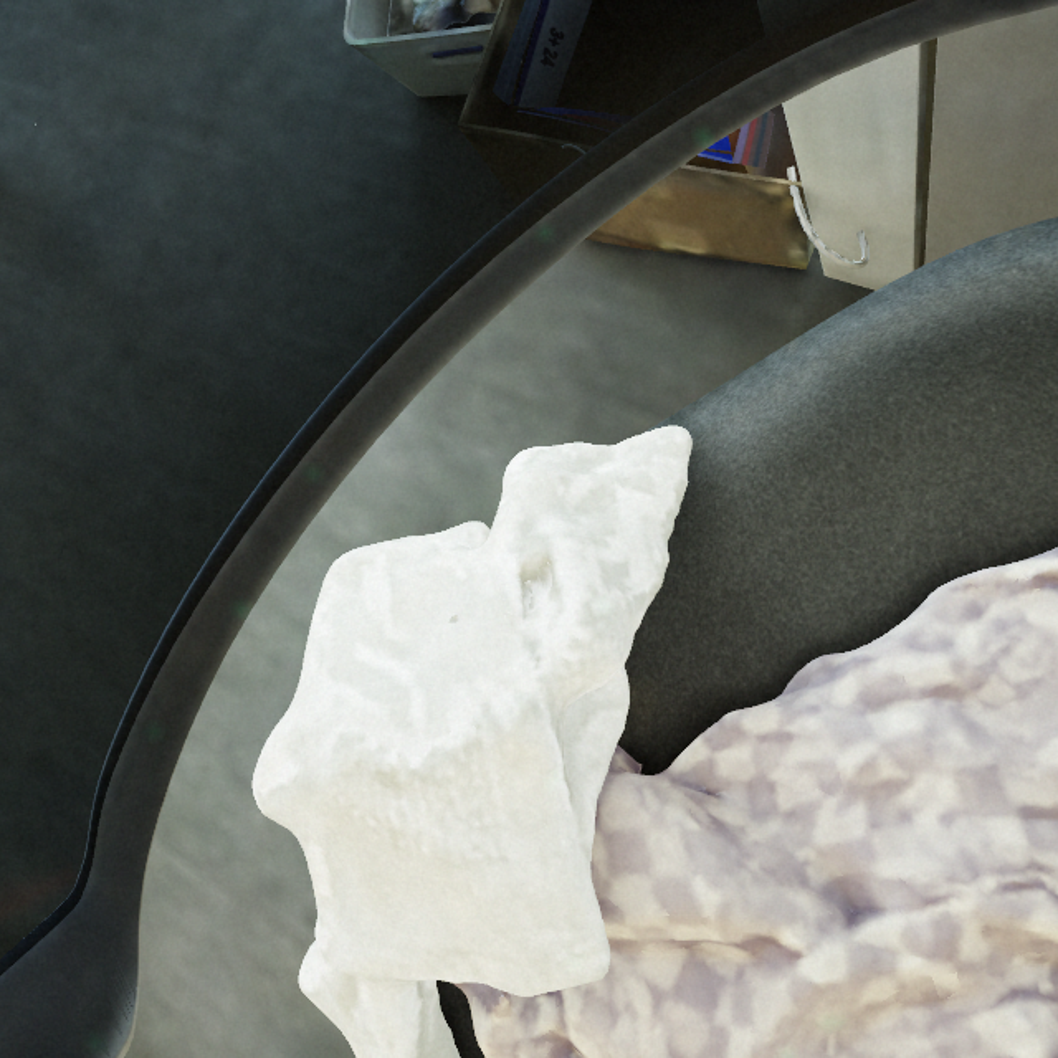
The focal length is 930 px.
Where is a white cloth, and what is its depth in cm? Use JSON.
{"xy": [508, 701], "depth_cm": 30.2}
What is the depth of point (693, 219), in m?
1.015
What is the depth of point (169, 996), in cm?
136.5
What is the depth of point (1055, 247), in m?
0.331
